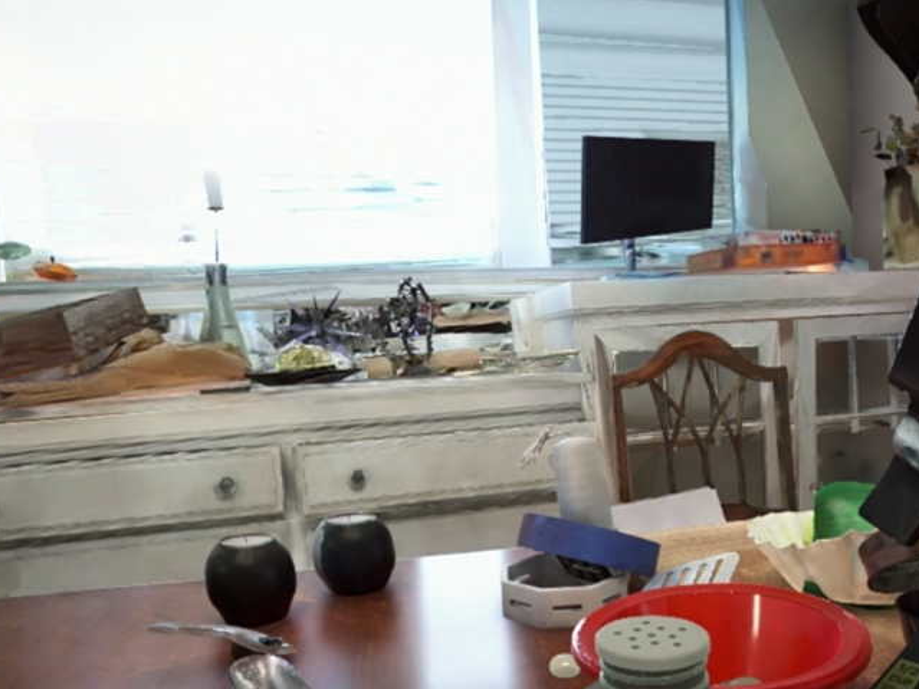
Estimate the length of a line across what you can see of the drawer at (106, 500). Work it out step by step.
True size ≈ 14.6 cm
Edge pixels: (102, 456), (110, 529)
Apparent size = √((110 - 102)² + (529 - 456)²) = 73 px
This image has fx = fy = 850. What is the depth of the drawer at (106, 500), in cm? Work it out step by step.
Distance from the camera = focal length · true size / apparent size = 850 · 14.6 / 73 = 170.0 cm
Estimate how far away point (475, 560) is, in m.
0.759
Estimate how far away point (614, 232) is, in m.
2.066
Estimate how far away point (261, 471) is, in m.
1.754
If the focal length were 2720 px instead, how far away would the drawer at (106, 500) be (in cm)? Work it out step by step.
Distance from the camera = focal length · true size / apparent size = 2720 · 14.6 / 73 = 544.0 cm
